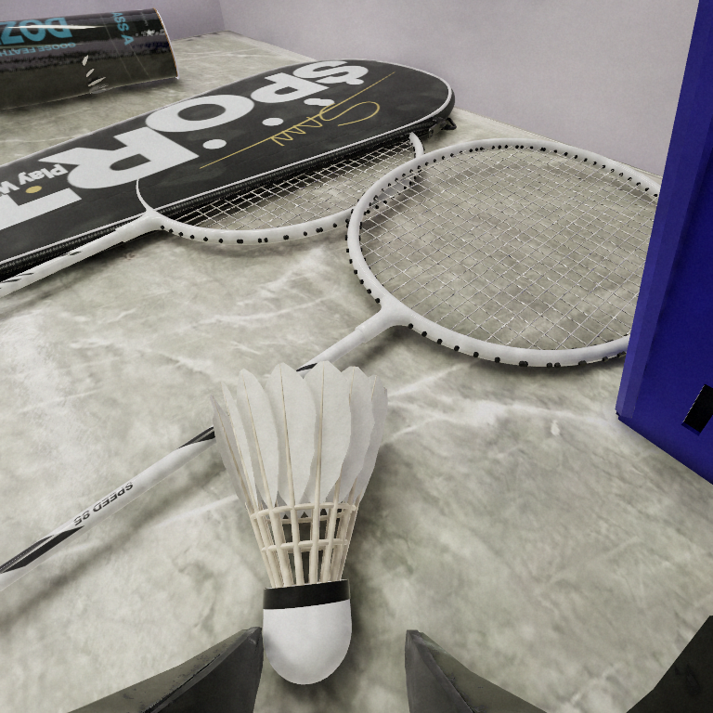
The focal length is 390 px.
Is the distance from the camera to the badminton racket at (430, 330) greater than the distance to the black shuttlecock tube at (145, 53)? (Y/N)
N
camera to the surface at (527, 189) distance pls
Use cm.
Approximately 31.1 centimetres.
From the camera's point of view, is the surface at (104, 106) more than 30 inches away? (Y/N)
N
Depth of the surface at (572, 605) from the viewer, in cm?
About 13.2 centimetres from the camera.
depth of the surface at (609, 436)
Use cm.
The camera is 17.2 centimetres from the surface at (609, 436).
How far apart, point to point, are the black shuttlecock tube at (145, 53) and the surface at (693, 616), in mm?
Close to 644 millimetres.
